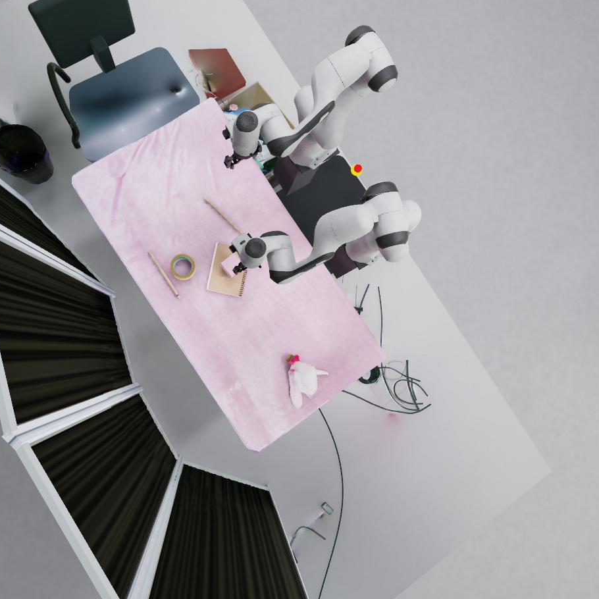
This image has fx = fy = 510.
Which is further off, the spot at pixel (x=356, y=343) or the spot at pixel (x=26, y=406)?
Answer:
spot at pixel (x=356, y=343)
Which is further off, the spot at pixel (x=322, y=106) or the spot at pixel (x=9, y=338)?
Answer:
spot at pixel (x=322, y=106)
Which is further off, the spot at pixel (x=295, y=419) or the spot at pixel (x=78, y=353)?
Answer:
spot at pixel (x=295, y=419)
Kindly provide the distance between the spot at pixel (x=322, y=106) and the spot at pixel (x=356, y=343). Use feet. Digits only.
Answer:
3.4
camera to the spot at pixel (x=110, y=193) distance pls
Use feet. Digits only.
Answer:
6.9
